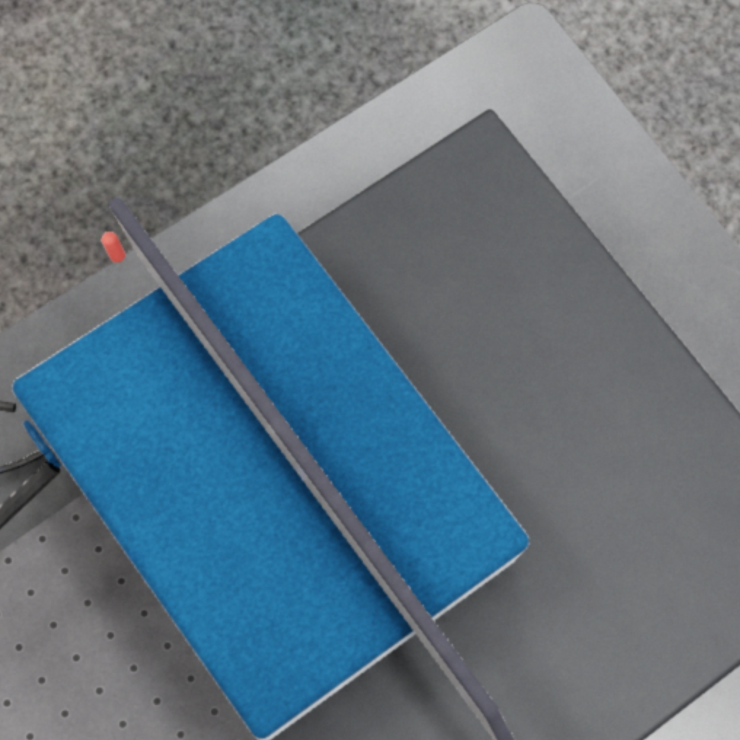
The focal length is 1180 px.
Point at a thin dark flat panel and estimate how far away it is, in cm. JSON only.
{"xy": [236, 372], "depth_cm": 59.8}
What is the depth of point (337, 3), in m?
1.680
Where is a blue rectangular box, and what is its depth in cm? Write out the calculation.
Pixel: (195, 532)
Edge pixels: (78, 339), (336, 690)
Span in pixels = √((336 − 78)² + (690 − 339)²) = 436 px
Real span ≈ 23.0 cm
Distance from the camera = focal length × real span / span in pixels = 1180 × 23.0 / 436 = 62.2 cm
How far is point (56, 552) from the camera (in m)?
0.752
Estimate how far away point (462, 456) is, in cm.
62.0
